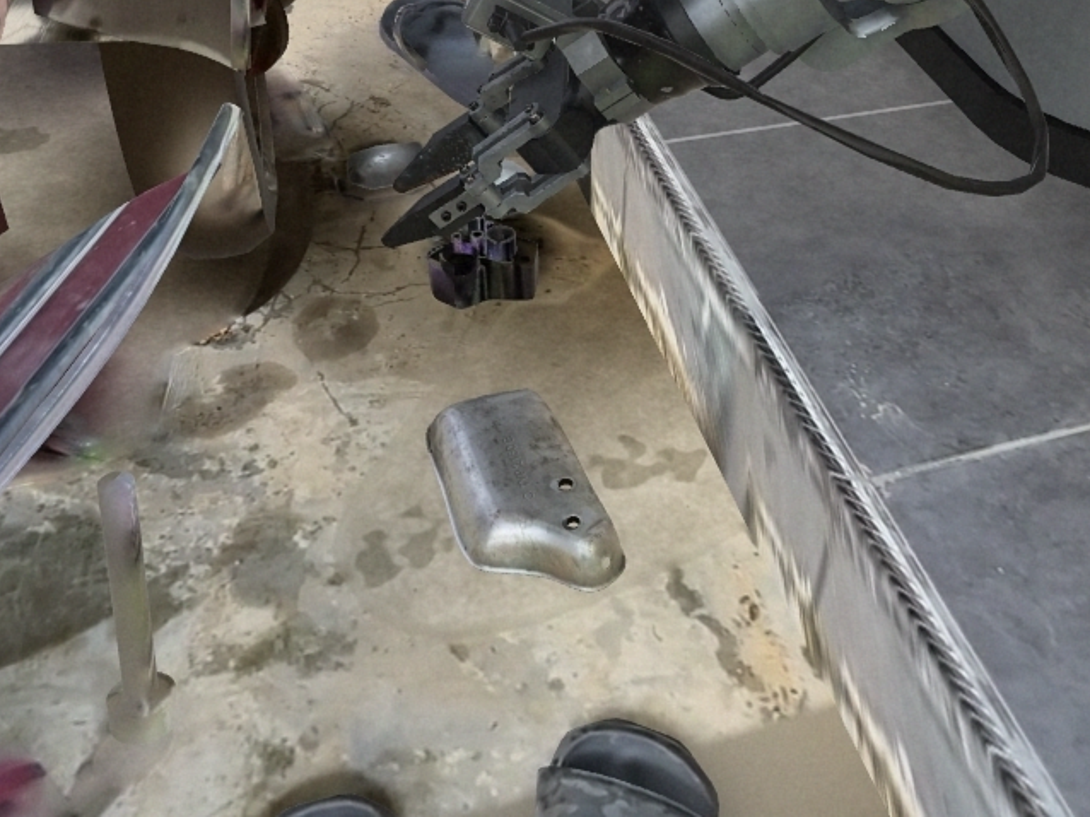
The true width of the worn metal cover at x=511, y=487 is 4.2 inches.
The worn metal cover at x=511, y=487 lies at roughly 36.3 inches from the camera.
